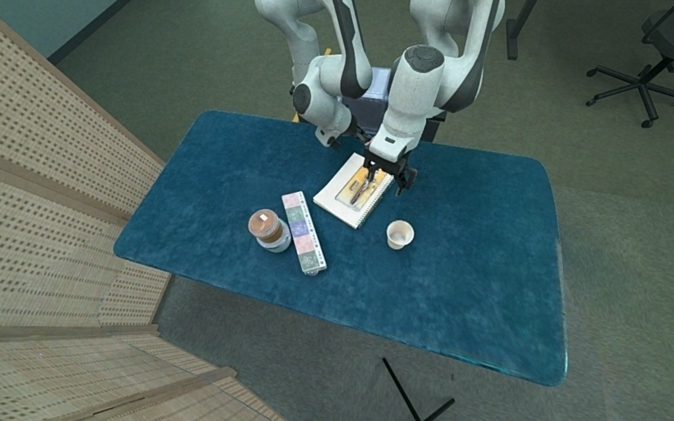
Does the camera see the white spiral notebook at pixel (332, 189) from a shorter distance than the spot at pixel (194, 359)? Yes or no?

Yes

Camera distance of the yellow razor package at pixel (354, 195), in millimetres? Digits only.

826

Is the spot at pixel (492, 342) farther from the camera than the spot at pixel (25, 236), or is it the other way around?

spot at pixel (25, 236)

